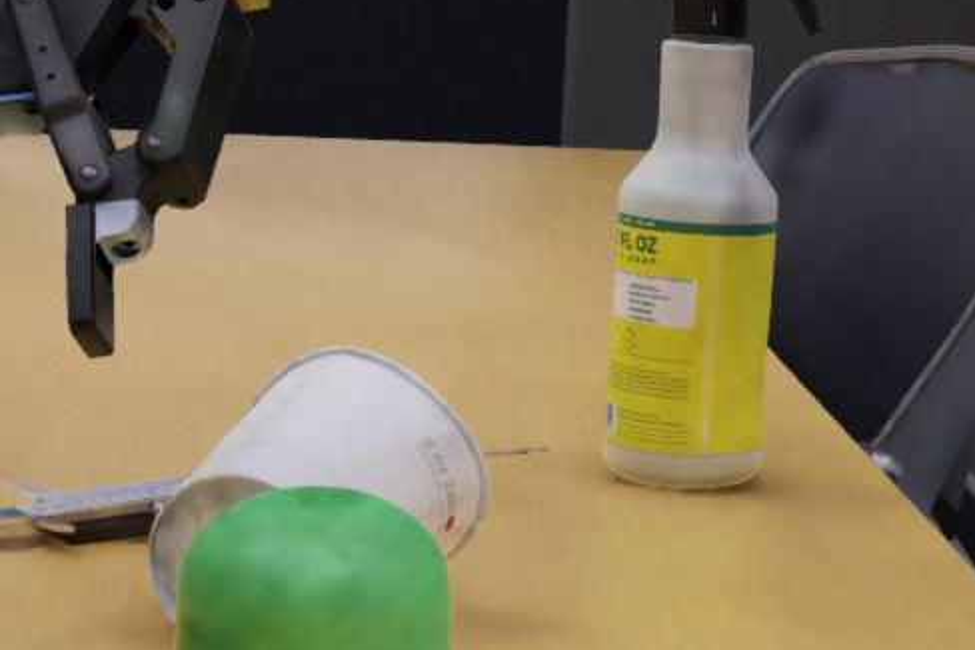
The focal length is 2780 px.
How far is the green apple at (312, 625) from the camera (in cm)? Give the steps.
Physical size: about 7.6 cm
Endpoints: (175, 625), (451, 625)
Size in the image = 451 - 175 = 276 px
Distance from the camera = focal length * physical size / size in the image = 2780 * 7.6 / 276 = 76.6 cm
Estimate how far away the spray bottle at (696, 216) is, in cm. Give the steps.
Physical size: about 18.7 cm
Endpoints: (680, 487), (707, 42)
Size in the image = sqrt((707 - 680)^2 + (487 - 42)^2) = 446 px
Distance from the camera = focal length * physical size / size in the image = 2780 * 18.7 / 446 = 116.6 cm
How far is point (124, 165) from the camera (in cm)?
75.7
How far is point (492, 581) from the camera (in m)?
1.001
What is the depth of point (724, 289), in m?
1.168
